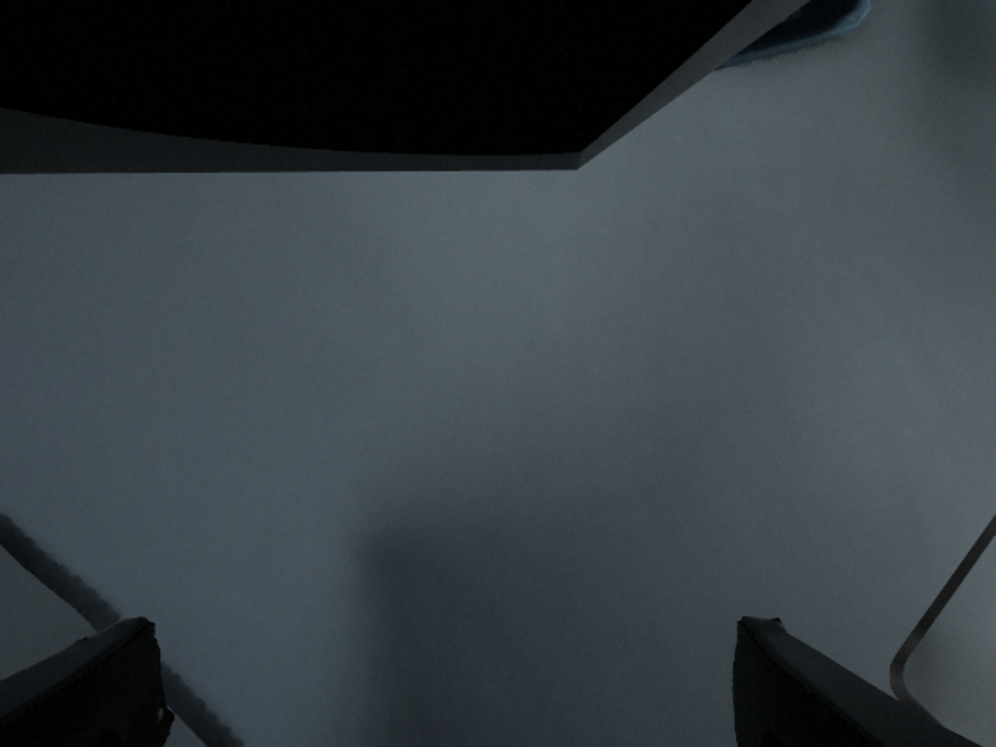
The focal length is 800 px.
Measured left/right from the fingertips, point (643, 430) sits 3.9 cm to the right.
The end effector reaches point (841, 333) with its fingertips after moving 8.8 cm to the right, 1.2 cm up and 9.8 cm forward.
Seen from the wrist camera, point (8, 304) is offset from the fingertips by 9.0 cm to the left.
